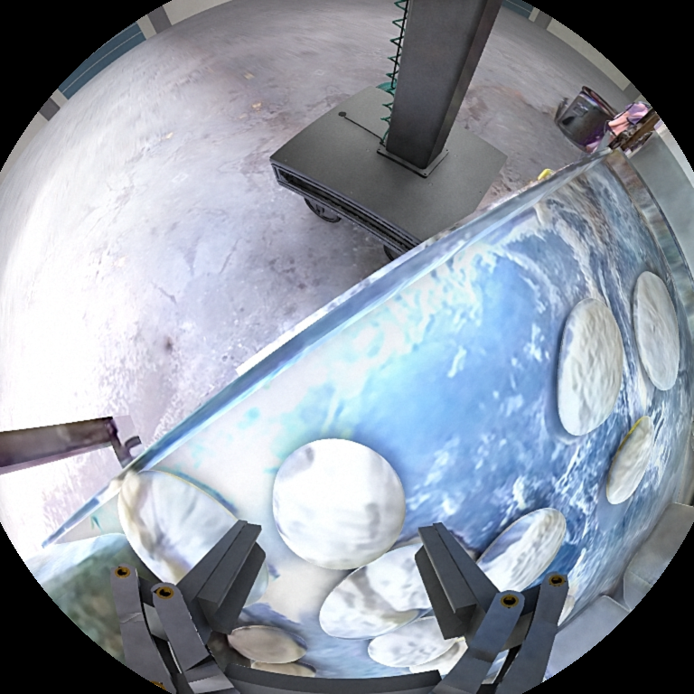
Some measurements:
Pixel (448, 131) and the white flattened dough round at (642, 295): which of them is farther from the lens?
=> pixel (448, 131)
Estimate the distance that separates pixel (525, 287) and the white flattened dough round at (642, 295).
=> 18.1 cm
Estimate the distance between the camera and pixel (379, 620).
=> 11.6 cm
